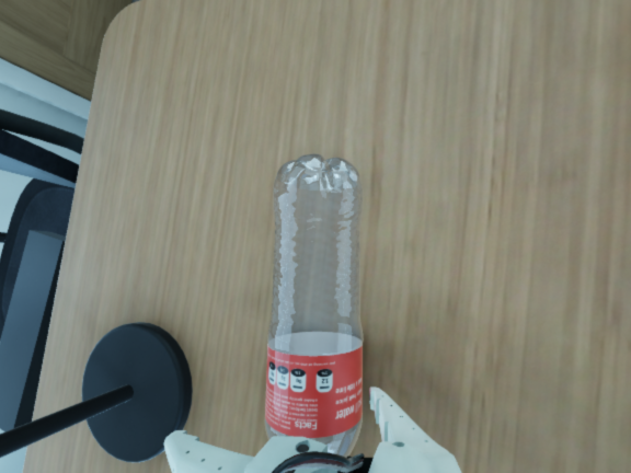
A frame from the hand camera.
Estimate, in the real 3D scene, the distance from the point at (247,139) to the clear bottle seen at (313,339).
193 mm

Tell me which of the point at (554,94) and the point at (207,1) is more distant from the lens.
the point at (207,1)

Is the point at (247,139) out past 600 mm from the camera? True or false?
false

Guess how far the clear bottle seen at (313,339) is from the lens.
176 mm

The point at (190,230) and the point at (484,140): which of them is farther from the lens?
the point at (190,230)

what is distance of the point at (432,315) to the camera
210 mm

How far away does the point at (516,70) sit from the point where this was shot?
204 mm

